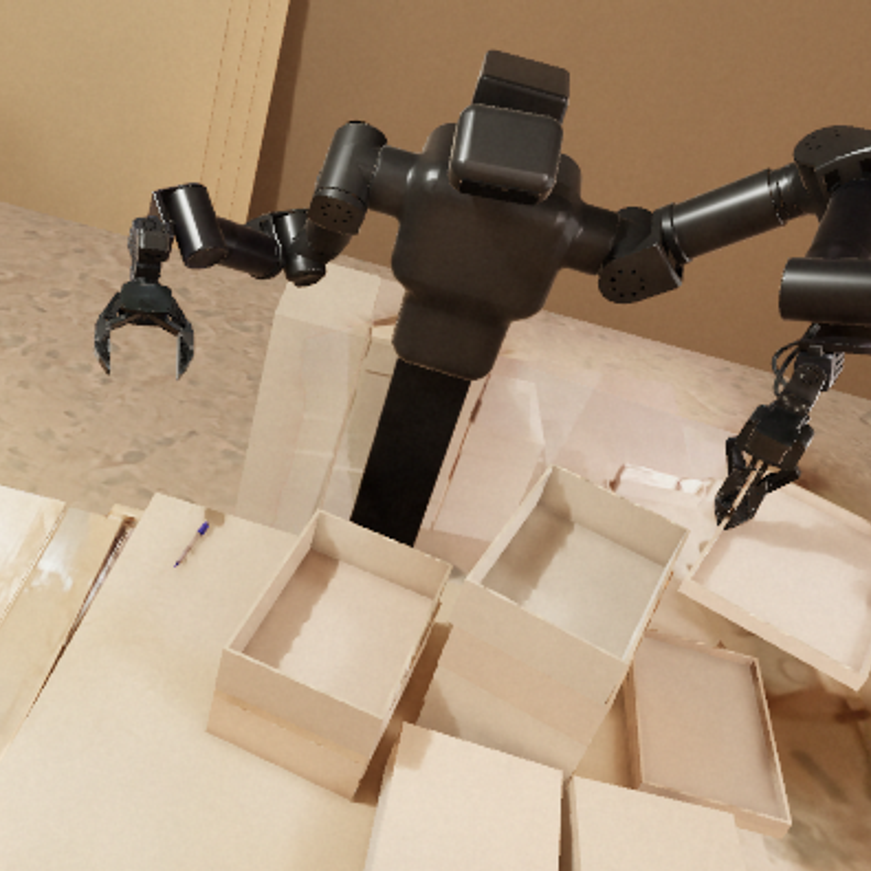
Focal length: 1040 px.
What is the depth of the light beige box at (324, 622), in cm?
157.3
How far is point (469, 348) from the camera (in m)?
1.74
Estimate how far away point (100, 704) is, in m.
1.52
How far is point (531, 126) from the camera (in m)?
1.45
